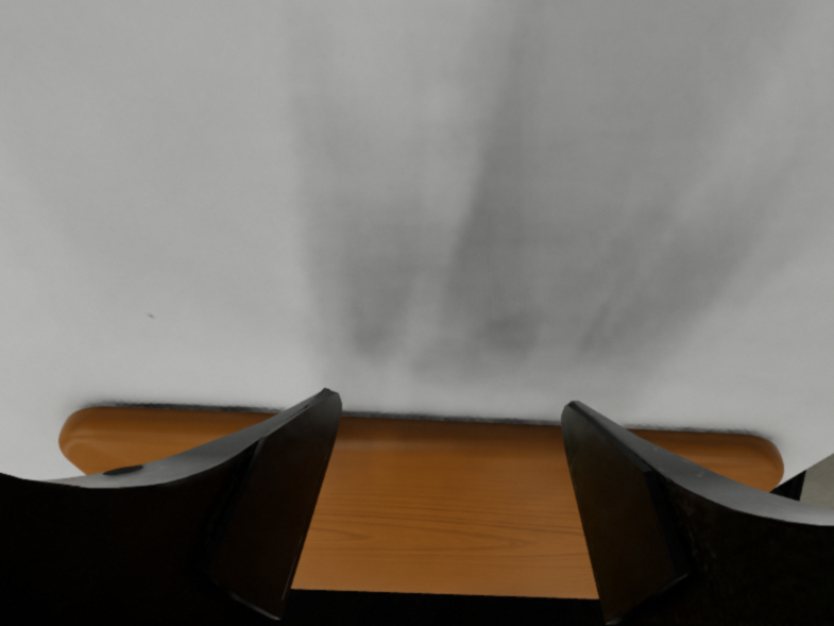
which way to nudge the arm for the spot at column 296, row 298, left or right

left

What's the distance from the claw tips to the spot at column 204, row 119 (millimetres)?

110

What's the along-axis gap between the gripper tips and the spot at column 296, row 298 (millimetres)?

24

